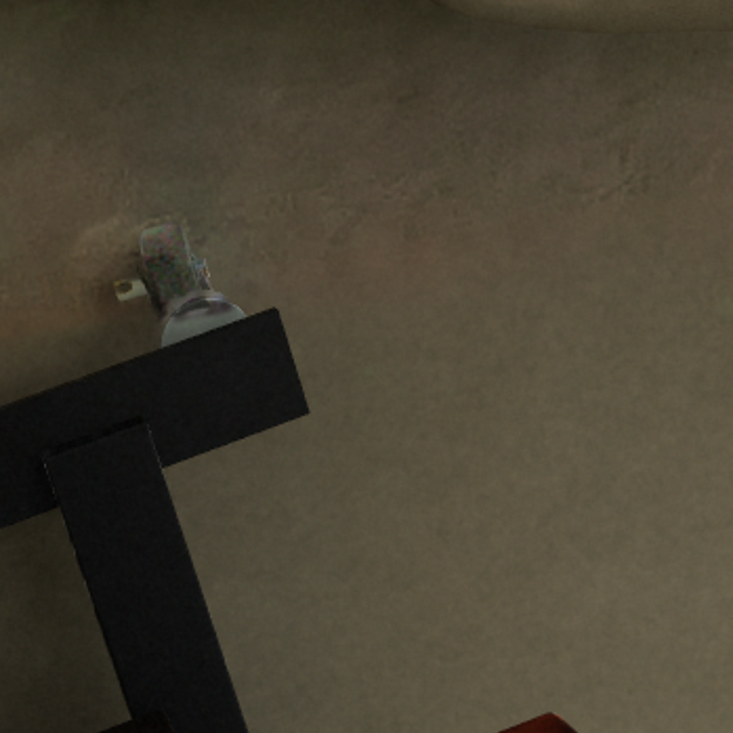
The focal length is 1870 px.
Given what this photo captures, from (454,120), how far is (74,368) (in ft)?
1.058

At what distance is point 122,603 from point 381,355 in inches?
10.84

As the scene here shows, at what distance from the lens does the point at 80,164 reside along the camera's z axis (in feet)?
4.145

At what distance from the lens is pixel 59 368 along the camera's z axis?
1296 millimetres

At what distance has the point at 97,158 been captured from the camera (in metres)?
1.266

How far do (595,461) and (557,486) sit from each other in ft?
0.114

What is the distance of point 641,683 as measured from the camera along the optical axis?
1499mm

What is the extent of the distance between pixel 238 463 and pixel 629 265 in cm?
32.5

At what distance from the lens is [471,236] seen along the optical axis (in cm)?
136.2

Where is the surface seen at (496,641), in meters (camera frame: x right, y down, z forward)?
(0.097, 0.208, 1.452)

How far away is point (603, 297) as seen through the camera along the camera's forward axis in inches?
55.34

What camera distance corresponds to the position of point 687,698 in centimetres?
151.4

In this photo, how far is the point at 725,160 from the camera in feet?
4.616

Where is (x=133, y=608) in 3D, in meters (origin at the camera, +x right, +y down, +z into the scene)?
(-0.152, 0.157, 1.222)

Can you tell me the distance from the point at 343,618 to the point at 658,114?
438mm

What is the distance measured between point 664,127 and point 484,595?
0.375 m

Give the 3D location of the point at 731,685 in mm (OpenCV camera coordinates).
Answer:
(285, 249, 1524)

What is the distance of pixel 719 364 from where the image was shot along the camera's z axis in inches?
57.02
